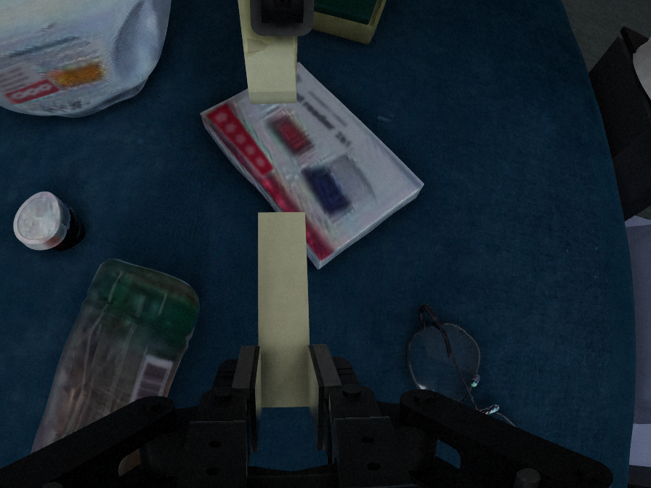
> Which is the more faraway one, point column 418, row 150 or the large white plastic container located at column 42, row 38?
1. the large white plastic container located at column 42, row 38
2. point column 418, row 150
2
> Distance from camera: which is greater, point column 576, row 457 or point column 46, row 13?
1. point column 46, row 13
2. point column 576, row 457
1
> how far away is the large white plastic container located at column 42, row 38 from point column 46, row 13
0.017 metres
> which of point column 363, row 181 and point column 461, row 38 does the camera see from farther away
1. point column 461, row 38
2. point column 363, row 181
1
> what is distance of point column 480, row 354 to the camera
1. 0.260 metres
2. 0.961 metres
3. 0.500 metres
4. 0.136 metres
1
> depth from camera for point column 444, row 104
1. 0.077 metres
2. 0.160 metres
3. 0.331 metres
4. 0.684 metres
3
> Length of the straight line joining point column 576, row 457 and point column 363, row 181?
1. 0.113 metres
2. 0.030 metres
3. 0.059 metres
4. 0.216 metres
4
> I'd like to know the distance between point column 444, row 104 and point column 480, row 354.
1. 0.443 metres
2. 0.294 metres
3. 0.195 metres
3
